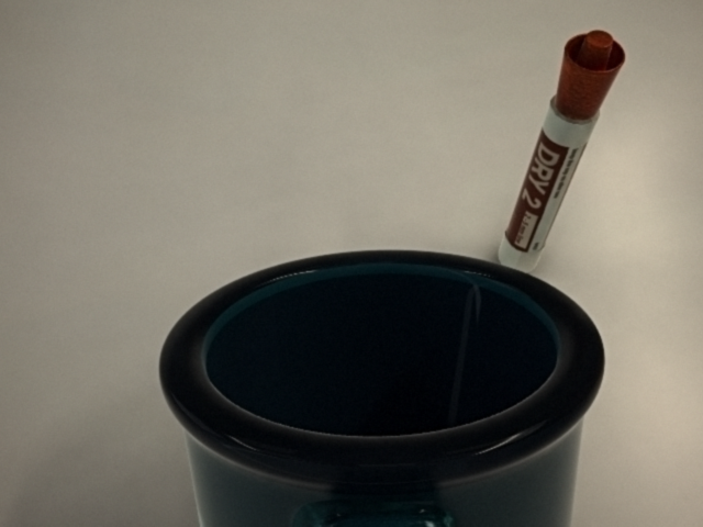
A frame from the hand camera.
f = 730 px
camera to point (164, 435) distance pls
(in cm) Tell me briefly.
Roughly 26.7 cm from the viewpoint.
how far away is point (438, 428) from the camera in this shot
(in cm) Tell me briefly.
The depth is 23.2 cm.
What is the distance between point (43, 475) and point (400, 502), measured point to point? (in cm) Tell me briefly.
Roughly 17.2 cm.
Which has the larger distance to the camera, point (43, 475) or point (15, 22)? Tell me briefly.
The more distant is point (15, 22).
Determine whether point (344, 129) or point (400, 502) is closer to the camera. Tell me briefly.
Point (400, 502) sits closer.
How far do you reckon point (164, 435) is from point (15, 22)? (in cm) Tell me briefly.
Roughly 26.0 cm in a straight line.
